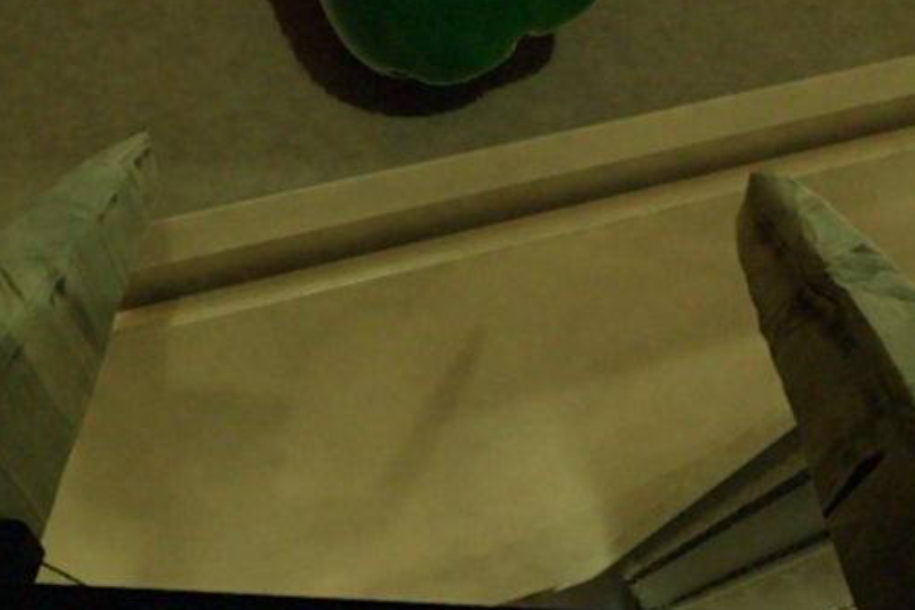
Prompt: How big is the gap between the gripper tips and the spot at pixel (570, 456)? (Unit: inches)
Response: About 15.1 in from the spot at pixel (570, 456).

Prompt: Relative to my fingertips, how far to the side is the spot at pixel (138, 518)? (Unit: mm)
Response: Maybe 126 mm to the left.

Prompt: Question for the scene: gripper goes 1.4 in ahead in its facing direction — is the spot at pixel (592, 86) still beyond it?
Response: Yes

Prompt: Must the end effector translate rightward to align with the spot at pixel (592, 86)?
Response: Yes

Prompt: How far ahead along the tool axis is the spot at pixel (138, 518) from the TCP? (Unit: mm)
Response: The spot at pixel (138, 518): 60 mm.

